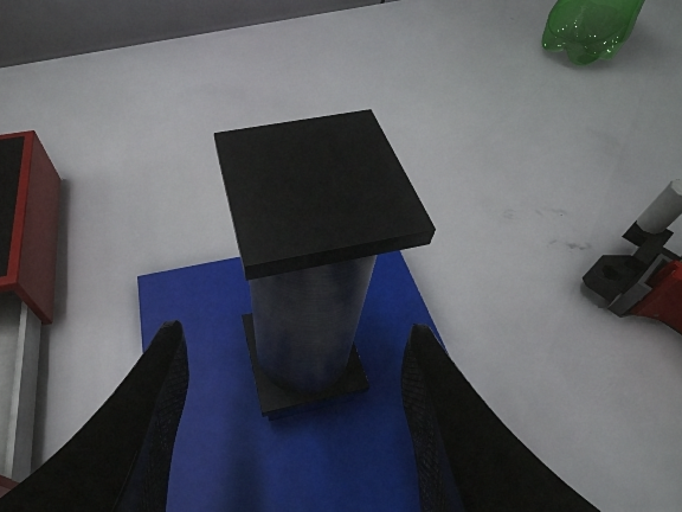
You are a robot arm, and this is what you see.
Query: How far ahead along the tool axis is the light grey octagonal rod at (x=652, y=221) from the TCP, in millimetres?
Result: 110 millimetres
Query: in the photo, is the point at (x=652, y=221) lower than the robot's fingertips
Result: no
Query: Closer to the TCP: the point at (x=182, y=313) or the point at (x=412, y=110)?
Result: the point at (x=182, y=313)
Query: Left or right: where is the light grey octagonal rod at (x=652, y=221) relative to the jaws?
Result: right
